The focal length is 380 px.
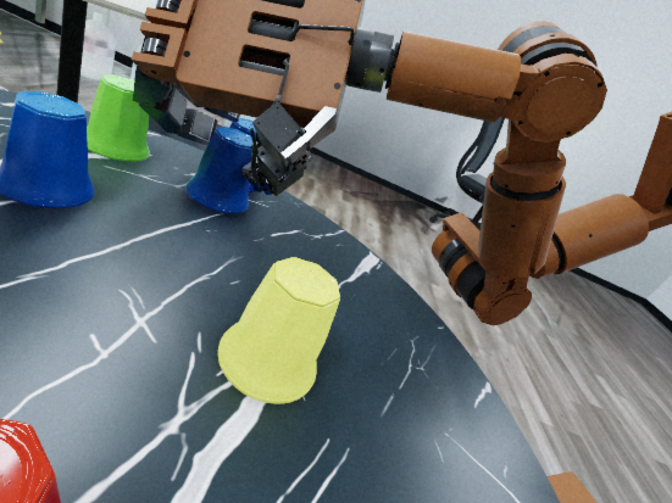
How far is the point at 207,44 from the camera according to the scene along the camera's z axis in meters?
0.280

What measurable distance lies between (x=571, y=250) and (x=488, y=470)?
36.4cm

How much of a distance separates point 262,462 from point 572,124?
32.5 cm

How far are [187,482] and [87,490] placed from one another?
4.4 centimetres

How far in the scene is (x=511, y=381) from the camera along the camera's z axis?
1.741 meters

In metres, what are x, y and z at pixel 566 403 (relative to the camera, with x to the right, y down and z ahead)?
(1.041, 0.690, 1.786)

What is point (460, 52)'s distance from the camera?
0.278 metres

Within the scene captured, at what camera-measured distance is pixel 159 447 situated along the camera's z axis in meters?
0.199

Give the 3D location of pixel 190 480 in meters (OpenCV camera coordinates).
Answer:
(-0.074, 0.117, 0.193)

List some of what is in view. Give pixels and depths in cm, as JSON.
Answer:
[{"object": "blue plastic cup", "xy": [222, 194], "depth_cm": 41.6}, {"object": "yellow plastic cup", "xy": [299, 325], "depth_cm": 23.3}]

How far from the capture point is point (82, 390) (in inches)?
8.07

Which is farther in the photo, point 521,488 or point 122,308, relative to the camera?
point 521,488

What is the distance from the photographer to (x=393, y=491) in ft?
0.782

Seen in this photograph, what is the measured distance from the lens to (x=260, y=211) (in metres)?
0.472

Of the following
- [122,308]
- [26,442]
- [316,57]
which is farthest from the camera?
[316,57]

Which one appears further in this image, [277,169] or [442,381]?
[442,381]

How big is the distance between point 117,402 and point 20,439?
4.15 inches

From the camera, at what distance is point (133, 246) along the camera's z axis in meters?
0.318
